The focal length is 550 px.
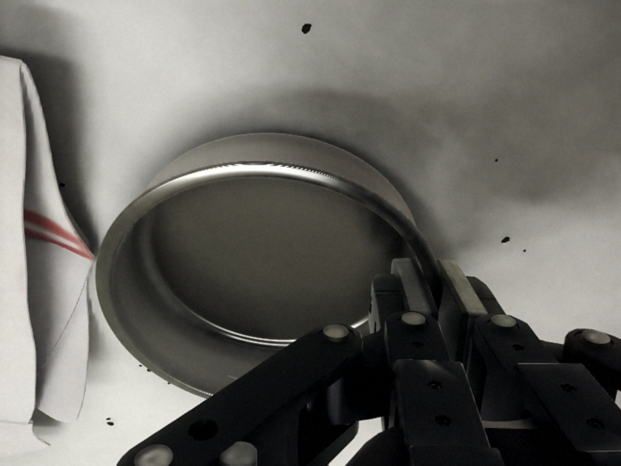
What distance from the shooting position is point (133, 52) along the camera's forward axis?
143 millimetres

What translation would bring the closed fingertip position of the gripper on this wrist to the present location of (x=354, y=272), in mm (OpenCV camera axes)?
(-19, -5, 11)

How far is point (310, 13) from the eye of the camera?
0.137m

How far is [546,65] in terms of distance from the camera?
144 millimetres

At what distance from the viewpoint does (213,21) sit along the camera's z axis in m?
0.138

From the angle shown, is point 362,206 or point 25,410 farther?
point 25,410

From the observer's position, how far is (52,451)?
25.9 centimetres

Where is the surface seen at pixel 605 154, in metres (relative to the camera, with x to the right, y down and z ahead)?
(0.085, -0.023, 0.160)

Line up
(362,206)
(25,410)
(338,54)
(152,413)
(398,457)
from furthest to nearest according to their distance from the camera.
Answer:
(152,413), (25,410), (362,206), (338,54), (398,457)

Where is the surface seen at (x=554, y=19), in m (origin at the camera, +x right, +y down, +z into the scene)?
(0.060, -0.053, 0.137)

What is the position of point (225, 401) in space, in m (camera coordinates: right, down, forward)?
(-0.015, 0.030, 0.099)

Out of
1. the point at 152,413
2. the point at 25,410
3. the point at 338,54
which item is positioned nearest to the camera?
the point at 338,54

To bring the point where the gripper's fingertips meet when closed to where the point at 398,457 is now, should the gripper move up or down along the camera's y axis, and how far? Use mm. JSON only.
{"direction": "down", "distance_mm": 18}

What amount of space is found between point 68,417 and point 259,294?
0.274ft

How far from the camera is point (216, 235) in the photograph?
174 mm

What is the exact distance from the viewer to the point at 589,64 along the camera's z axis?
14.4cm

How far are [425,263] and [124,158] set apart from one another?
0.092m

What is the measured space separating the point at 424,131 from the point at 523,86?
0.028 metres

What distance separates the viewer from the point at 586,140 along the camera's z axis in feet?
0.516

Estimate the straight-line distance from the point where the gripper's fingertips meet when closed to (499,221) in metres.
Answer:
0.034

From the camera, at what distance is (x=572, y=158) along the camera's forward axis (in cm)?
16.1

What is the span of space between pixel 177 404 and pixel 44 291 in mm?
77

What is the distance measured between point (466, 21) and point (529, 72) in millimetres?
23

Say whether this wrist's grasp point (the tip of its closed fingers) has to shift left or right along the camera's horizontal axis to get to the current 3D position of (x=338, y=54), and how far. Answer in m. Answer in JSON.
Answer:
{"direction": "left", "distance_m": 0.027}

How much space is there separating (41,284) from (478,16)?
0.524ft

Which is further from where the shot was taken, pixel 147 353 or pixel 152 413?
pixel 152 413

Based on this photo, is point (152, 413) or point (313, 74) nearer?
point (313, 74)
